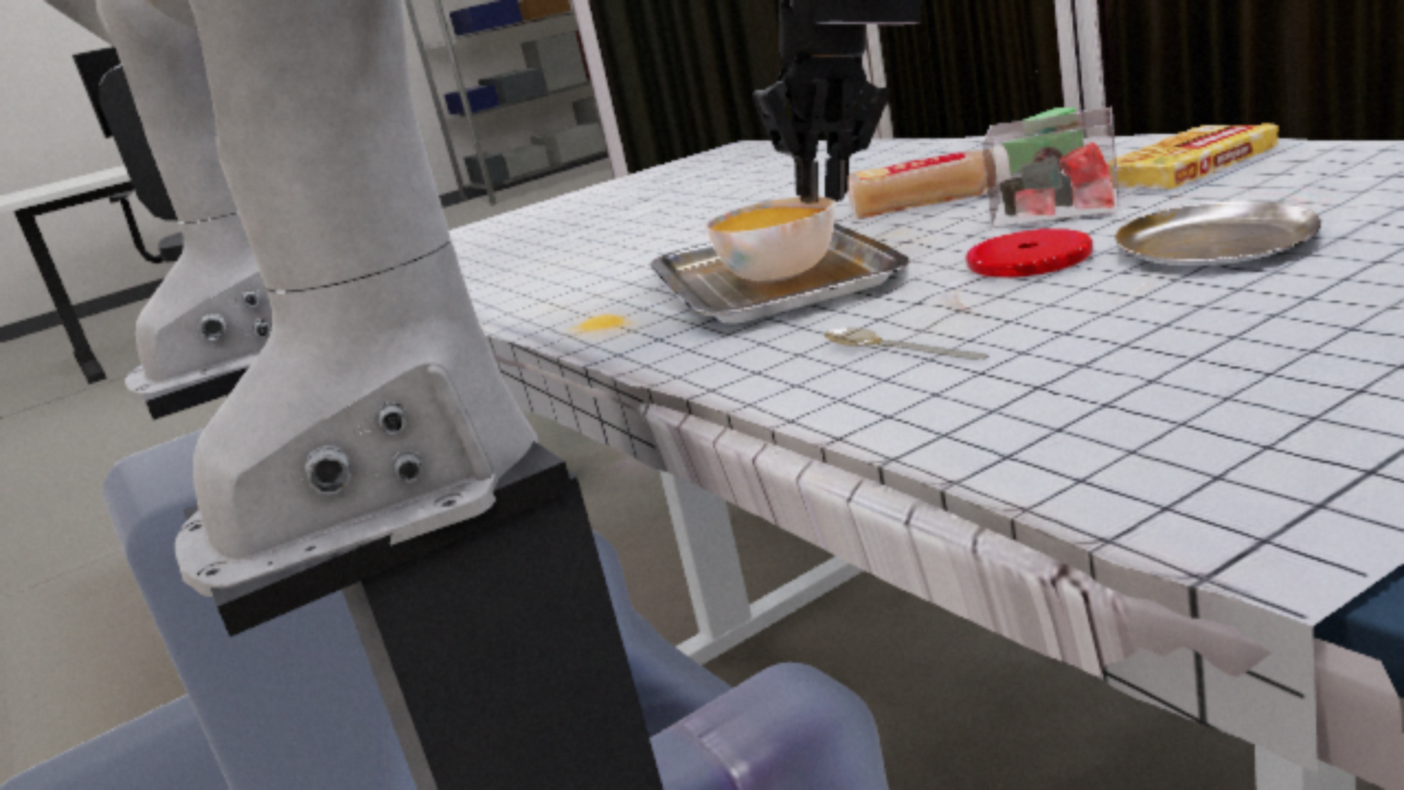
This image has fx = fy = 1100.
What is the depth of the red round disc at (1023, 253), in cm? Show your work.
Real size ≈ 9.6 cm
Edge pixels: (965, 261), (1092, 245)
Size in the image = sqrt((1092 - 965)^2 + (261 - 245)^2) = 128 px
Depth = focal length * real size / size in the image = 1100 * 9.6 / 128 = 82.5 cm
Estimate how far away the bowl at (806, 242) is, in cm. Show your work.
Real size ≈ 10.4 cm
Edge pixels: (715, 250), (833, 230)
Size in the image = sqrt((833 - 715)^2 + (250 - 230)^2) = 120 px
Depth = focal length * real size / size in the image = 1100 * 10.4 / 120 = 95.3 cm
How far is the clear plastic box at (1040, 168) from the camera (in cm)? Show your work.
Real size ≈ 10.9 cm
Edge pixels: (985, 175), (1116, 159)
Size in the image = sqrt((1116 - 985)^2 + (175 - 159)^2) = 132 px
Depth = focal length * real size / size in the image = 1100 * 10.9 / 132 = 90.8 cm
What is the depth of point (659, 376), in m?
0.813
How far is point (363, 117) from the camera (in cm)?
58.2
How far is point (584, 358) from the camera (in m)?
0.892
